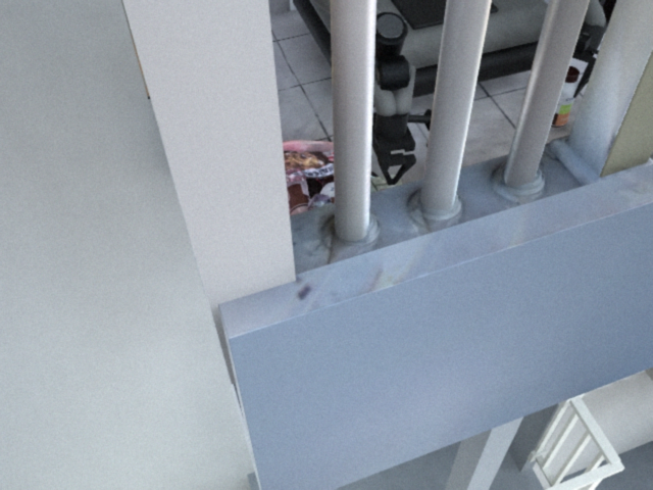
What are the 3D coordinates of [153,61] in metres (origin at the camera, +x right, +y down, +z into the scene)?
(-0.164, -0.173, 0.613)

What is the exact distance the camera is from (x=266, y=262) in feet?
2.912

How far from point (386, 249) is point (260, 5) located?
45.7 cm

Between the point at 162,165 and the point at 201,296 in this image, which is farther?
the point at 201,296

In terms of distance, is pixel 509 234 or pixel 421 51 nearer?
pixel 509 234

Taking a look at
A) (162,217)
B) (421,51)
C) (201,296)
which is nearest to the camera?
(421,51)

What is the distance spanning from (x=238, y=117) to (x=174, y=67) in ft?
0.306

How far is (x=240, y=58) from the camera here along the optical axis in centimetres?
64.4

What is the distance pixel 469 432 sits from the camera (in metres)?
1.494

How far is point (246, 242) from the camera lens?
2.765ft

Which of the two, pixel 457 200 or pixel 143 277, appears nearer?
pixel 457 200

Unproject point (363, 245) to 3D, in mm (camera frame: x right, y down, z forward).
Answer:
(60, 1, 1036)

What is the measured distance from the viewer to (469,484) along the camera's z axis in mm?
2175

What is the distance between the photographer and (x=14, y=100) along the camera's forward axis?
1739 mm

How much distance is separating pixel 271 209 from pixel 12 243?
158.1cm

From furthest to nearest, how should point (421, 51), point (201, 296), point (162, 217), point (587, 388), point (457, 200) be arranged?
point (201, 296), point (162, 217), point (587, 388), point (421, 51), point (457, 200)

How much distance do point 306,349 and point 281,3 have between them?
112.7 cm

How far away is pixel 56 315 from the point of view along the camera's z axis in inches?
94.47

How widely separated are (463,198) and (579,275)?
0.242 meters

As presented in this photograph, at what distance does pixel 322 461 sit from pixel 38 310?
1.480m

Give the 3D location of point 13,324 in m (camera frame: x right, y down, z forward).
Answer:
(-1.136, 0.287, 2.351)

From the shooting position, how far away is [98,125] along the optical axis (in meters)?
1.883

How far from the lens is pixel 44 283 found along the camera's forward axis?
7.411ft
